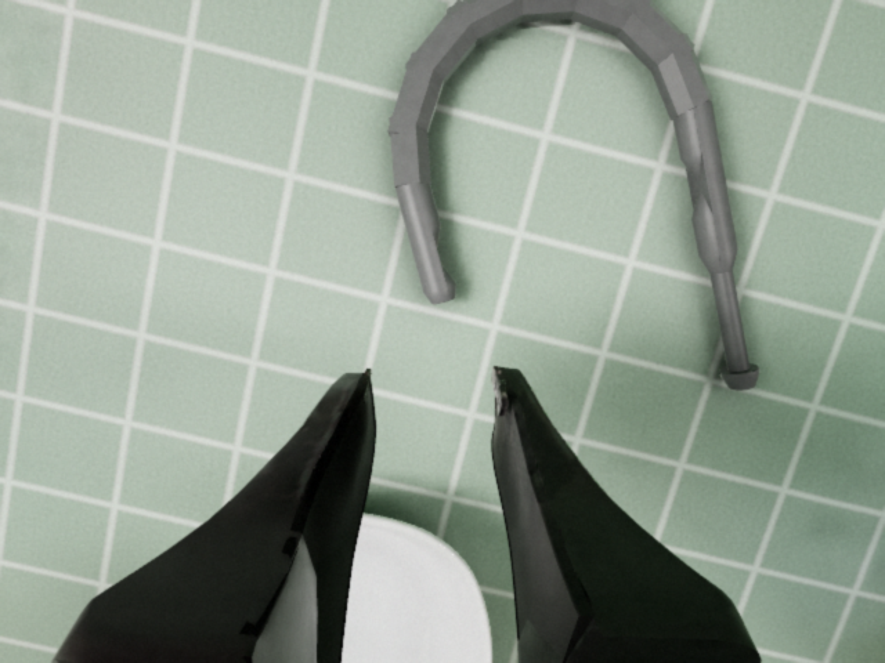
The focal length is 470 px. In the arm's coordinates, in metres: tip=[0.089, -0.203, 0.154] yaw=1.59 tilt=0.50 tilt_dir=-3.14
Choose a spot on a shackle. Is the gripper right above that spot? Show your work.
Shackle: pixel (634, 18)
Spot straight below the gripper: (435, 339)
Error right in the image ~ 0.071 m
Error up in the image ~ 0.119 m
Image right, in the arm's axes = (cos(yaw), sin(yaw)) = (cos(1.59), sin(1.59)) = (-0.019, 1.000)
Image up, in the arm's axes = (-sin(yaw), cos(yaw)) = (-1.000, -0.019)
Move = error right * image right + error up * image up = 0.071 * (-0.019, 1.000) + 0.119 * (-1.000, -0.019) = (-0.120, 0.069) m
Goal = tip + move = (0.089, -0.203) + (-0.120, 0.069) = (-0.031, -0.134) m
Length of the move = sqrt((-0.120)**2 + 0.069**2) = 0.138 m
Lined up (within 0.02 m)? 0.138 >= 0.02, so no
